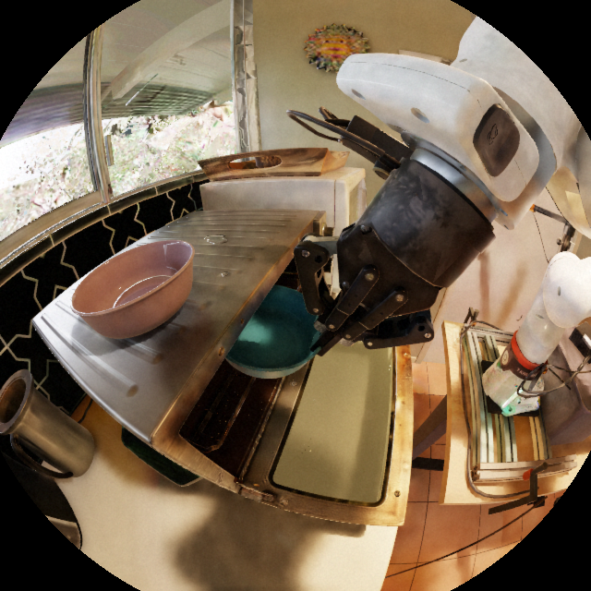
The wooden tray at (314, 159) has a depth from the camera of 44.6 cm.
The oven rack at (241, 401) has a depth from the camera of 21.4 cm.
The pink container at (110, 295) has a depth from the camera of 17.1 cm.
The metal container at (81, 439) has a depth from the camera of 22.1 cm.
The spot at (295, 105) has a depth from the camera of 81.6 cm.
